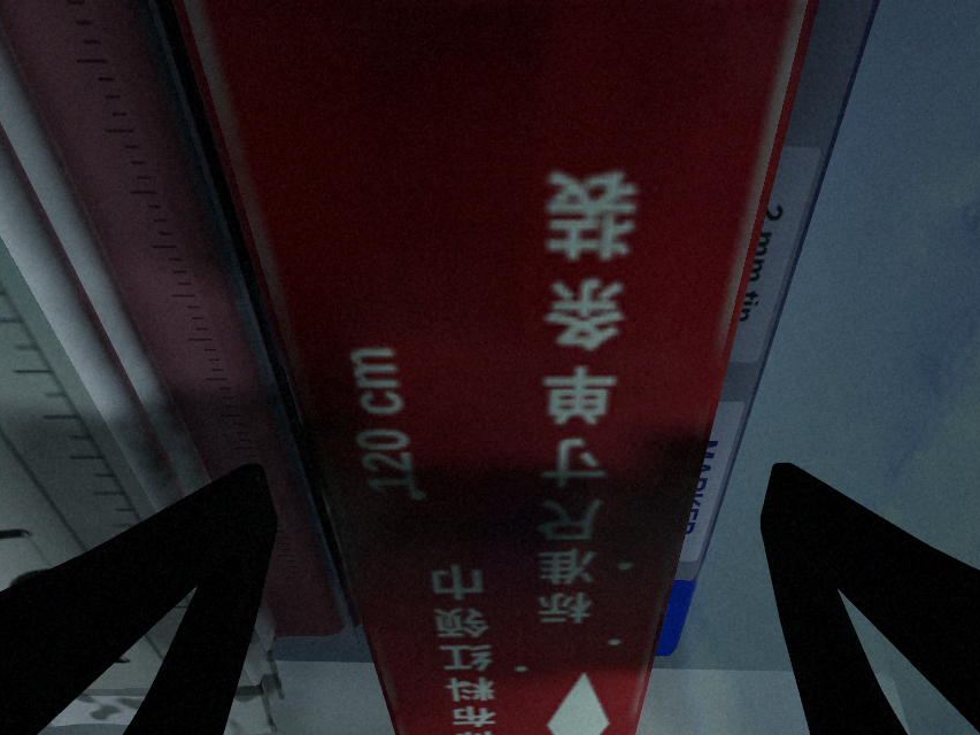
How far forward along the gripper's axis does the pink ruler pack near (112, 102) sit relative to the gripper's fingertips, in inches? 0.7 inches along the approach axis.
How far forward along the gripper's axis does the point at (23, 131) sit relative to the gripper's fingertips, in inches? 0.5 inches along the approach axis.
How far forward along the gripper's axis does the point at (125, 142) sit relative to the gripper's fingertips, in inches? 0.8 inches along the approach axis.
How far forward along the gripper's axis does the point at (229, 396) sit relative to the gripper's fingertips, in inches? 1.1 inches along the approach axis.
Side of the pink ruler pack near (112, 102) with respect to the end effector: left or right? I'd say left.
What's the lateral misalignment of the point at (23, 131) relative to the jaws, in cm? 6.9 centimeters to the left, approximately.
